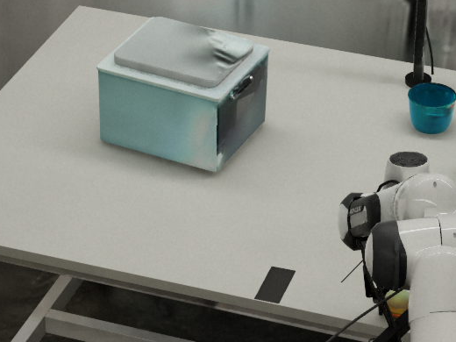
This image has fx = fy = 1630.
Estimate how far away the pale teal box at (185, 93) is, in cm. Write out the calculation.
True size ≈ 38.8 cm
Opposite edges: (98, 70), (265, 114)
Apparent size = sqrt((265 - 98)^2 + (114 - 70)^2) = 173 px
Depth = focal length * true size / apparent size = 1630 * 38.8 / 173 = 365.6 cm
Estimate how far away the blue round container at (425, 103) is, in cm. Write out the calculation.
True size ≈ 9.7 cm
Opposite edges: (409, 108), (454, 108)
Apparent size = 454 - 409 = 45 px
Depth = focal length * true size / apparent size = 1630 * 9.7 / 45 = 351.4 cm
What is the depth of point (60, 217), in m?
3.333
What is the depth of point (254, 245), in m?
3.260
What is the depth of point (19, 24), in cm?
430.6
